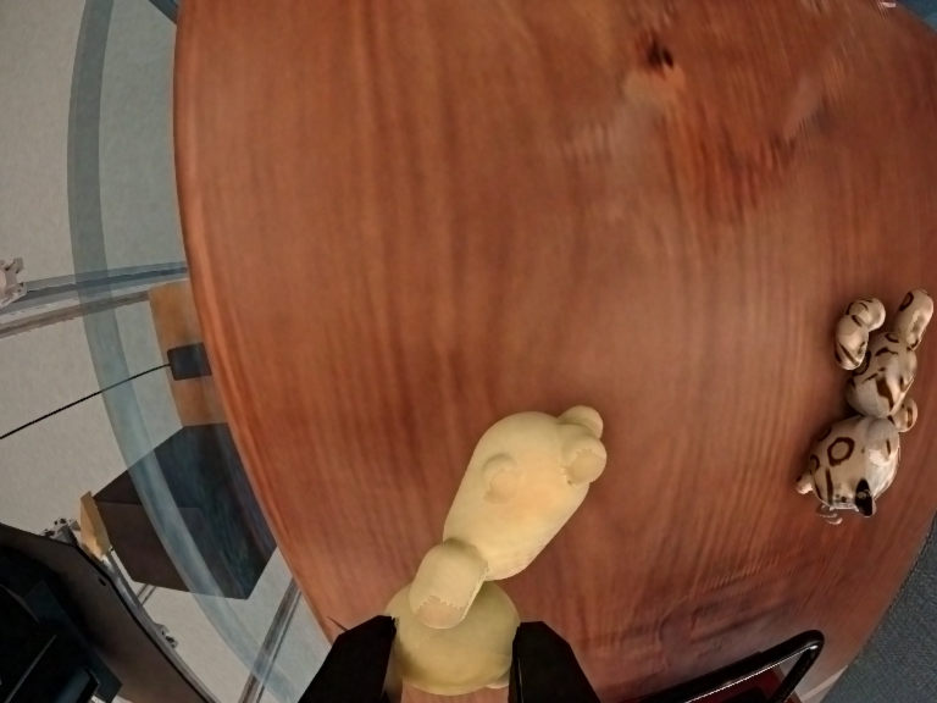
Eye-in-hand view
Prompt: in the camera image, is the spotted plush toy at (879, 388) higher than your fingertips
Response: yes

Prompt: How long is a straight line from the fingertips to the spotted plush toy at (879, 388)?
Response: 15.4 centimetres

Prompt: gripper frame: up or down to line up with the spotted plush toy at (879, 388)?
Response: up

